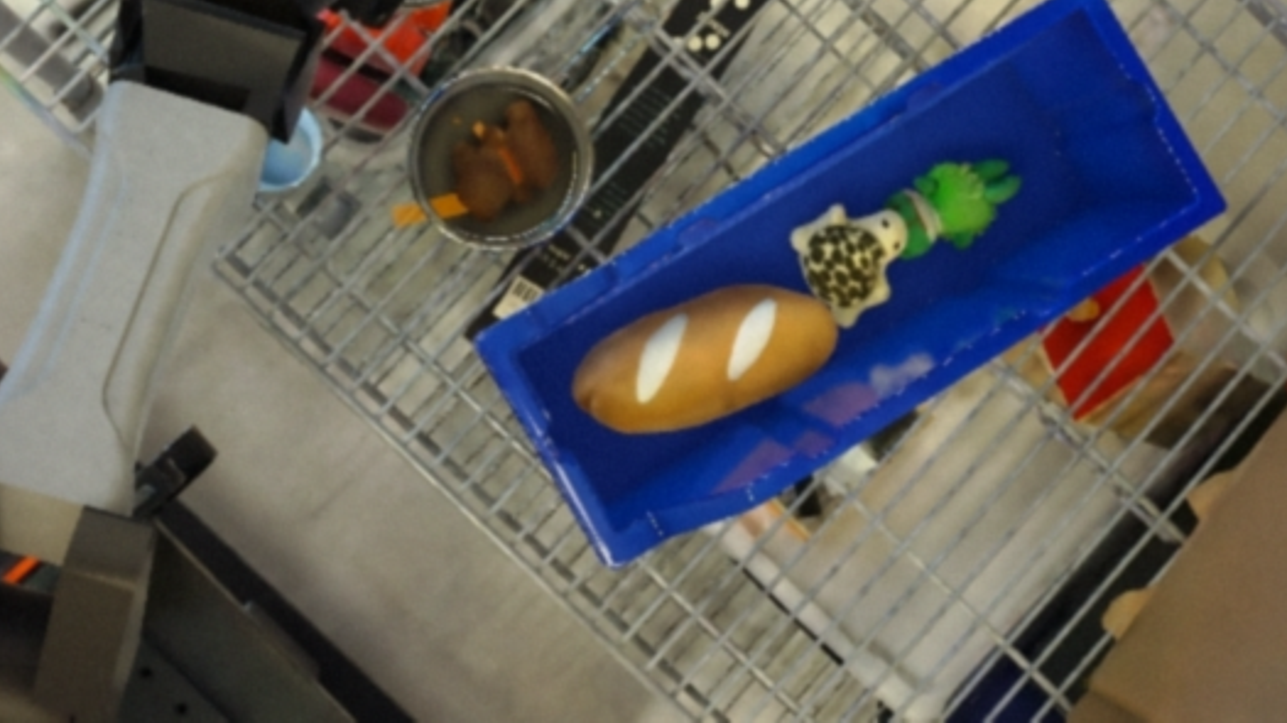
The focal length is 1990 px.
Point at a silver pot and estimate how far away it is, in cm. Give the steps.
Location: (432, 155)
Edge pixels: (521, 68), (582, 205)
Apparent size = √((582 − 521)² + (205 − 68)²) = 150 px
True size ≈ 7.9 cm
Depth = focal length × true size ÷ apparent size = 1990 × 7.9 ÷ 150 = 104.8 cm
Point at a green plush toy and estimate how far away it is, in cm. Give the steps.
Location: (945, 199)
Edge pixels: (926, 172), (974, 237)
Apparent size = √((974 − 926)² + (237 − 172)²) = 81 px
True size ≈ 4.5 cm
Depth = focal length × true size ÷ apparent size = 1990 × 4.5 ÷ 81 = 110.6 cm
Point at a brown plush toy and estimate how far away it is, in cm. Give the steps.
Location: (516, 165)
Edge pixels: (431, 203), (548, 136)
Apparent size = √((548 − 431)² + (203 − 136)²) = 135 px
True size ≈ 7.4 cm
Depth = focal length × true size ÷ apparent size = 1990 × 7.4 ÷ 135 = 109.1 cm
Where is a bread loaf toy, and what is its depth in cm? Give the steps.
Location: (709, 351)
Edge pixels: (578, 405), (831, 311)
Apparent size = √((831 − 578)² + (405 − 311)²) = 270 px
True size ≈ 14.3 cm
Depth = focal length × true size ÷ apparent size = 1990 × 14.3 ÷ 270 = 105.4 cm
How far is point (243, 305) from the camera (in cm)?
105.8
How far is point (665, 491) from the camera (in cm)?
102.8
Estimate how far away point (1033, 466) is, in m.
1.553
